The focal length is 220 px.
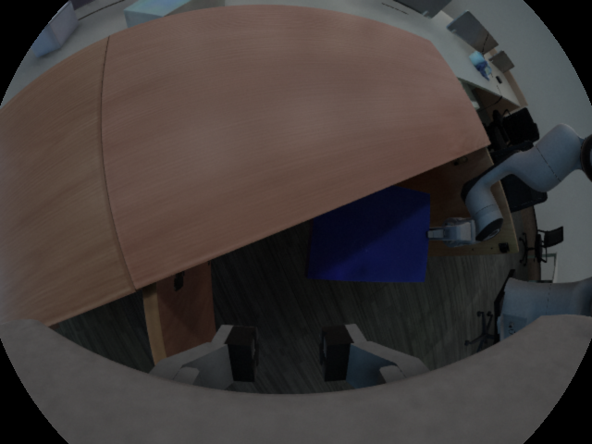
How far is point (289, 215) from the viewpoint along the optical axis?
0.752ft

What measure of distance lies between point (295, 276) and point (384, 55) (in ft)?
3.389

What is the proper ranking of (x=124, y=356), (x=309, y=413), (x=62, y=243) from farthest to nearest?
(x=124, y=356) → (x=62, y=243) → (x=309, y=413)

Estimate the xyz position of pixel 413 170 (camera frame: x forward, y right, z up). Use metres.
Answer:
(0.302, 0.182, 0.080)

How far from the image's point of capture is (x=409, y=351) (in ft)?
4.347

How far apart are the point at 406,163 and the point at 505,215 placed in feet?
2.000

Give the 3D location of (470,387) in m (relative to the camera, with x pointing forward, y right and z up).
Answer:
(0.024, 0.035, -0.033)

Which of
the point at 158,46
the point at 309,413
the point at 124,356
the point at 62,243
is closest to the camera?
the point at 309,413

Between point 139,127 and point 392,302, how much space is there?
1.546 meters

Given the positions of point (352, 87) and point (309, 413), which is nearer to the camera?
point (309, 413)

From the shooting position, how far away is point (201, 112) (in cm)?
21.2

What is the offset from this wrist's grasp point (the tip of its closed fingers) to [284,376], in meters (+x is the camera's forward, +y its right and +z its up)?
(0.949, -0.063, -0.825)

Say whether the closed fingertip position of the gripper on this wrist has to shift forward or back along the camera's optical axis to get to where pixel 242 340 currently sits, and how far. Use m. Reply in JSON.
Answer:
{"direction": "back", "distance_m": 0.016}

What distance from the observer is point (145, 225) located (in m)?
0.181

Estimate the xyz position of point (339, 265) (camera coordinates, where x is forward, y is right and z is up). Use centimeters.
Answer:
(46.6, 9.6, -9.6)

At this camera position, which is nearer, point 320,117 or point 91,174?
point 91,174

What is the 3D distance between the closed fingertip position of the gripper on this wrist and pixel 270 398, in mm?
54

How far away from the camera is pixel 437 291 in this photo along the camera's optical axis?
58.16 inches

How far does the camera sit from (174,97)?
203mm

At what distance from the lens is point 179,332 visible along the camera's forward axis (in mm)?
264

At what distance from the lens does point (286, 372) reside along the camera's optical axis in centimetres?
103.9

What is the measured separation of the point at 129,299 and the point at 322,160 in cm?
115.7

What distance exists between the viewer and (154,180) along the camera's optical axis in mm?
189

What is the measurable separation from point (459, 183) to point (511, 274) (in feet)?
1.238

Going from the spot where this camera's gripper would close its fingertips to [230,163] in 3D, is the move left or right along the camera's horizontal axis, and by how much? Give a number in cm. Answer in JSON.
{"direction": "left", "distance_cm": 6.5}

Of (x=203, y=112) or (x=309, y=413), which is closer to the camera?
(x=309, y=413)

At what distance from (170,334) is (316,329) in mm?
1061
